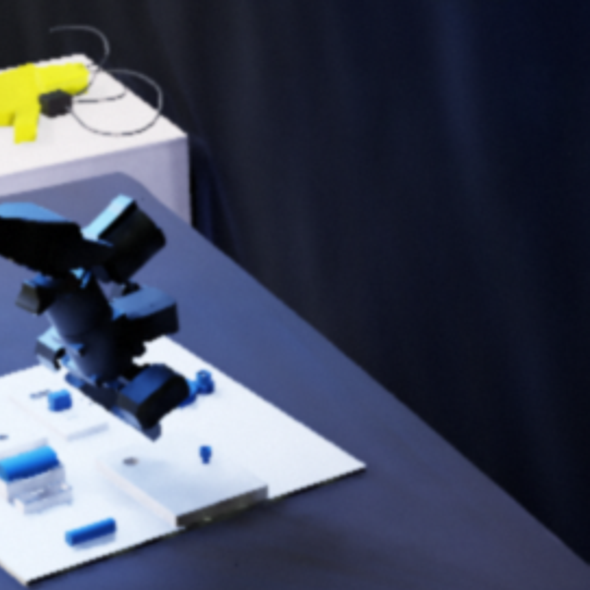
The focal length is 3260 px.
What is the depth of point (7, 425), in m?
3.26
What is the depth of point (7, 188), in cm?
434.8
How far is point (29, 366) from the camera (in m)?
3.42
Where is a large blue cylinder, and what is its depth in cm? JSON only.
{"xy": [40, 462], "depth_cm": 314.7}
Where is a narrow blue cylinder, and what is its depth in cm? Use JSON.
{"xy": [99, 525], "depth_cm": 305.5}
